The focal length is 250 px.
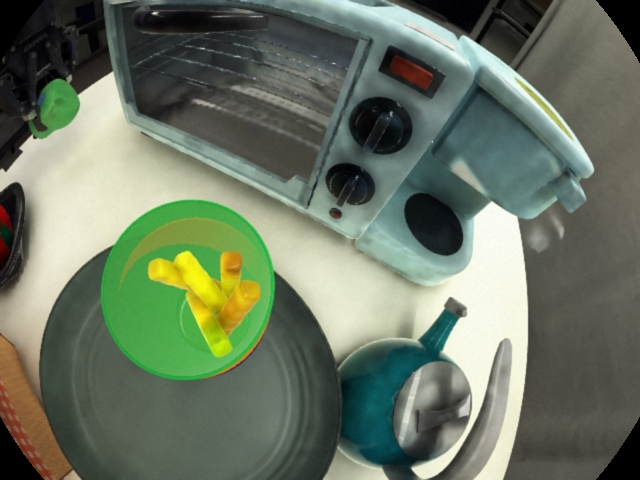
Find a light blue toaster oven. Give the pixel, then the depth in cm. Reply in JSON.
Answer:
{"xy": [380, 110], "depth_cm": 12.0}

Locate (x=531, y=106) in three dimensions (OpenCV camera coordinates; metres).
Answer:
(0.106, -0.067, 0.082)

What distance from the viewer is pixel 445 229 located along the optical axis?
0.818ft

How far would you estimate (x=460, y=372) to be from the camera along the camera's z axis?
0.143m

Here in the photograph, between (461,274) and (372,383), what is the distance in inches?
8.10

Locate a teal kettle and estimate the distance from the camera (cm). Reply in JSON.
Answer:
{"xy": [383, 362], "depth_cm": 15.7}

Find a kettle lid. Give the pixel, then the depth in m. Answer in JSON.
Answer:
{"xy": [418, 432], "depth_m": 0.114}

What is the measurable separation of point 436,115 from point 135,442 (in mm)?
312

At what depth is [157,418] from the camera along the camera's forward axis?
5.28 inches

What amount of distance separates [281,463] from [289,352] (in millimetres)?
97

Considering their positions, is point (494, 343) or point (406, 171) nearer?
point (406, 171)

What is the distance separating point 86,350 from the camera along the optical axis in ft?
0.448

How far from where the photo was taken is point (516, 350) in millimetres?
249

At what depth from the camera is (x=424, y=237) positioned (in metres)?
0.236

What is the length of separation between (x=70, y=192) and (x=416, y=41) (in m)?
0.376

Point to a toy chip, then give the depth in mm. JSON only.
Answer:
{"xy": [166, 271], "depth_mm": 112}

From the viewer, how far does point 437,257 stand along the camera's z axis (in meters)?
0.230

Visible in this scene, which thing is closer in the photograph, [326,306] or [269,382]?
[269,382]

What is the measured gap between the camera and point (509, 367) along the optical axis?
10.0cm

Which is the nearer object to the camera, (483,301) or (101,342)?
(101,342)

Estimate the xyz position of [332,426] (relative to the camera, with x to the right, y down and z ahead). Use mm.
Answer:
(9, 134, 146)
